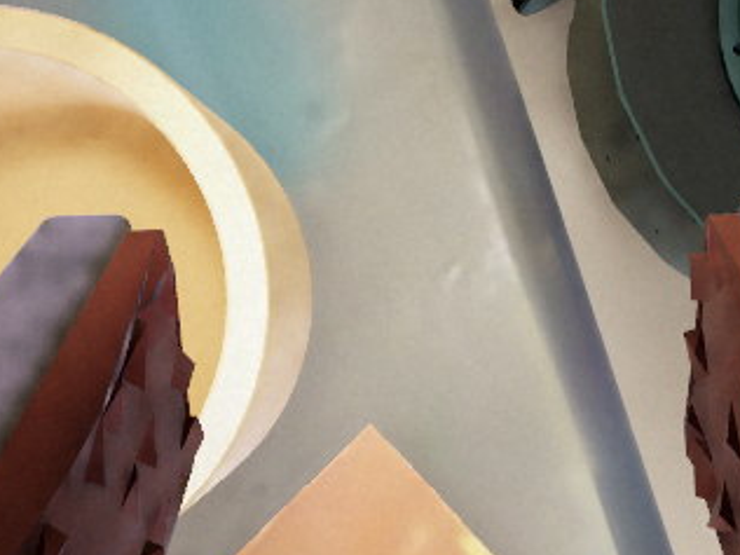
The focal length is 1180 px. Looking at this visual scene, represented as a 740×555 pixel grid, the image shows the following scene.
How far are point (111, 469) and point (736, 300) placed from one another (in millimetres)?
33

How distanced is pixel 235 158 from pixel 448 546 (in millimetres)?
98

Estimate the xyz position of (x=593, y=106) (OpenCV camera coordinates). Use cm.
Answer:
(17.0, -13.0, 89.3)

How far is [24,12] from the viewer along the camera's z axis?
176 millimetres

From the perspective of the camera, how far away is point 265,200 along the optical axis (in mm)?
190

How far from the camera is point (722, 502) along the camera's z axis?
6.4cm

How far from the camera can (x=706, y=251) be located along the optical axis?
0.230 ft

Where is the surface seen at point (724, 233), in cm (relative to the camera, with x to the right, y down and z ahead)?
(2.0, -0.3, 6.7)

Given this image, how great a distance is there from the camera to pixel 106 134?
0.230 meters

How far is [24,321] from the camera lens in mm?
60

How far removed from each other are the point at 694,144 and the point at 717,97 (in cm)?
3.5

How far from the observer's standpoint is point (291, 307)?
19.8 cm

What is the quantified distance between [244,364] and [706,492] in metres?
0.111

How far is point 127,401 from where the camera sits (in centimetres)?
6.2

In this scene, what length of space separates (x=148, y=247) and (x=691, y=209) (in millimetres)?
747

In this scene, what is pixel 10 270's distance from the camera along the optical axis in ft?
0.214

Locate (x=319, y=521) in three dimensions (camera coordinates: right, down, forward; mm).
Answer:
(-10, 48, 235)
